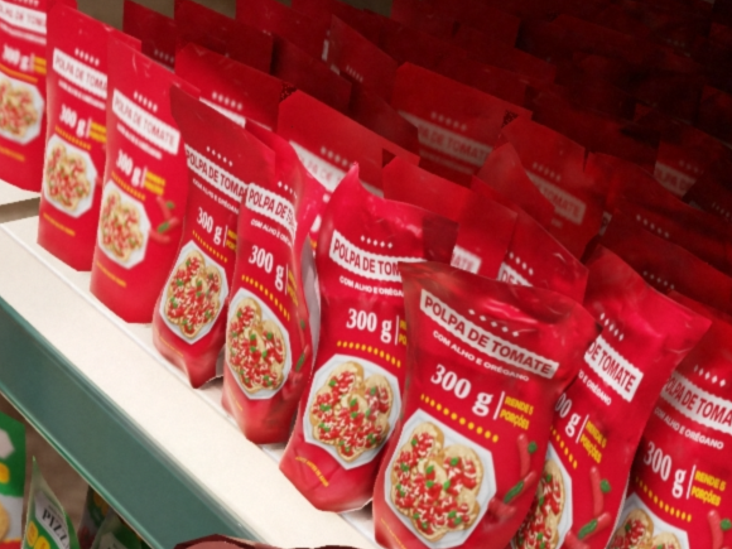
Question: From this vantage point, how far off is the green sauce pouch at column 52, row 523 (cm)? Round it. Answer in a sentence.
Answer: The camera is 100 centimetres from the green sauce pouch at column 52, row 523.

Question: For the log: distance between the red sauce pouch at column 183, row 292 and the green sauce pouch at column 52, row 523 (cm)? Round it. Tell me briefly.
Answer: Close to 34 centimetres.

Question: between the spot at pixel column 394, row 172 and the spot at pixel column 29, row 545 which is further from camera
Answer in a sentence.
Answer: The spot at pixel column 29, row 545 is farther.

